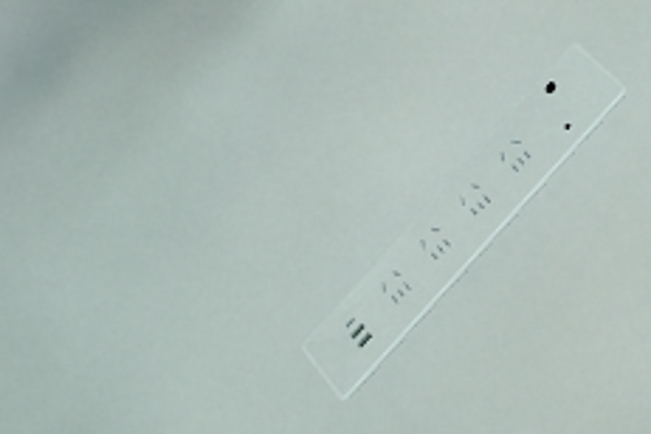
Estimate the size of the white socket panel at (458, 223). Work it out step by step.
Physical size ≈ 29.2 cm
Opposite edges: (321, 374), (602, 65)
Size in pixels = √((602 − 321)² + (374 − 65)²) = 418 px
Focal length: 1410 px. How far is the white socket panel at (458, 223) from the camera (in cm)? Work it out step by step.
Depth = focal length × physical size ÷ size in pixels = 1410 × 29.2 ÷ 418 = 98.5 cm
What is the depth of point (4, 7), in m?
1.290
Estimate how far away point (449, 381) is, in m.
0.945
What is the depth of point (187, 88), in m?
1.147
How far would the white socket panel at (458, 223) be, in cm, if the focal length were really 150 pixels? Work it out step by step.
Depth = focal length × physical size ÷ size in pixels = 150 × 29.2 ÷ 418 = 10.5 cm
